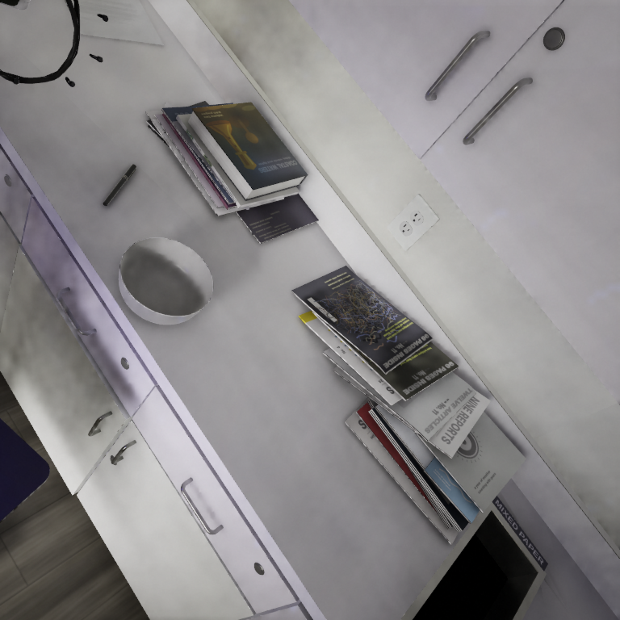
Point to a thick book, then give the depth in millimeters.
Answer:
(249, 167), 1233 millimeters

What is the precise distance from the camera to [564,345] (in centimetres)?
109.6

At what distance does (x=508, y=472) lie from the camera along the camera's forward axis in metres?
1.142

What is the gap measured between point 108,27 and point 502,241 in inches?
45.06

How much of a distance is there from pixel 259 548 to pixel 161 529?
34.6 cm

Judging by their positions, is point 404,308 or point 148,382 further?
point 404,308

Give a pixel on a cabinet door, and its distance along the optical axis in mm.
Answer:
(133, 509), 1257 mm

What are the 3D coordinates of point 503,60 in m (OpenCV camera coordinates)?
(0.242, -0.312, 0.690)

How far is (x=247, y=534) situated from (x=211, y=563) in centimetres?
18.7

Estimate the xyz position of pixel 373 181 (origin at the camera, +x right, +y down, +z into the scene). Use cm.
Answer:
(14.5, -29.4, 125.9)

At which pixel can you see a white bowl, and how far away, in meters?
[149,276], 1.043 meters

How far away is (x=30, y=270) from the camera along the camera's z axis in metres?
1.178

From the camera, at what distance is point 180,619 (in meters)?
1.287

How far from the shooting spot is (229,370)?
1.031m

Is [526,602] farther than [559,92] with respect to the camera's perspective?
Yes

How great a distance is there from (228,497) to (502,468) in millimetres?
571

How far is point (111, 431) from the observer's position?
3.833 ft

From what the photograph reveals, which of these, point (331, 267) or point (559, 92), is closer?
point (559, 92)

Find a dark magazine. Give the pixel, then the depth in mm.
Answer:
(419, 366), 1170 mm

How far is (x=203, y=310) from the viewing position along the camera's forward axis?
1.071m

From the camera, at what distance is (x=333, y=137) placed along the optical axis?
4.238 ft
